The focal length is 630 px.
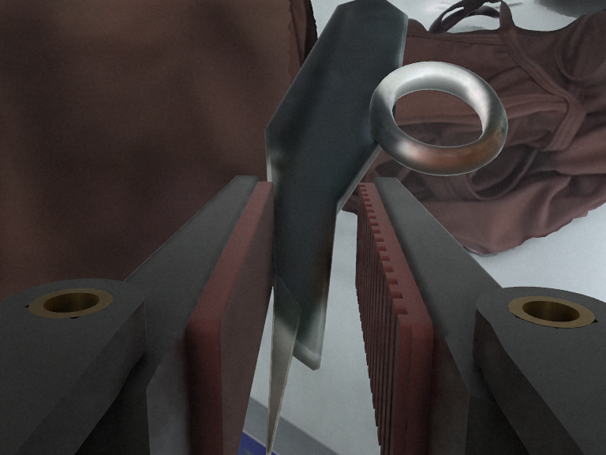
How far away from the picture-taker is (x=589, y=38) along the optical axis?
0.335 m

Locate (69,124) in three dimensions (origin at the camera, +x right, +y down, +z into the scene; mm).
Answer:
(-97, -43, 265)

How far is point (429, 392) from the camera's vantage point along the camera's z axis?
0.059m

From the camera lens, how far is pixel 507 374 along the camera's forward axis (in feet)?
0.131

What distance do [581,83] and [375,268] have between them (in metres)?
0.292

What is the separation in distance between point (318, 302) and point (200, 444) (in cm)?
5.6

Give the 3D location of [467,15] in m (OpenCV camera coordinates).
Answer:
(0.102, -0.131, 0.392)

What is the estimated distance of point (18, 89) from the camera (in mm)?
254

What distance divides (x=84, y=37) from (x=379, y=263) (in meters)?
0.218

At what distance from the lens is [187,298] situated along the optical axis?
2.43 inches

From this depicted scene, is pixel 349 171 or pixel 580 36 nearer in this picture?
pixel 349 171

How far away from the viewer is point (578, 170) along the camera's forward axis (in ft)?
1.062

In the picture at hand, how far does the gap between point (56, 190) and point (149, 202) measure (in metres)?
0.038

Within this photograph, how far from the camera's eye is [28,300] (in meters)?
0.048

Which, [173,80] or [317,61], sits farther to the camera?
[173,80]

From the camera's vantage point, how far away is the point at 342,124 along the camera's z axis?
0.144 m

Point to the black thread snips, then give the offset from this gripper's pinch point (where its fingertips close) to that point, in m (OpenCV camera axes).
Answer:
(334,118), offset (0.005, -0.027, 0.020)

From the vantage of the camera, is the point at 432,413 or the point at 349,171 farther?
the point at 349,171
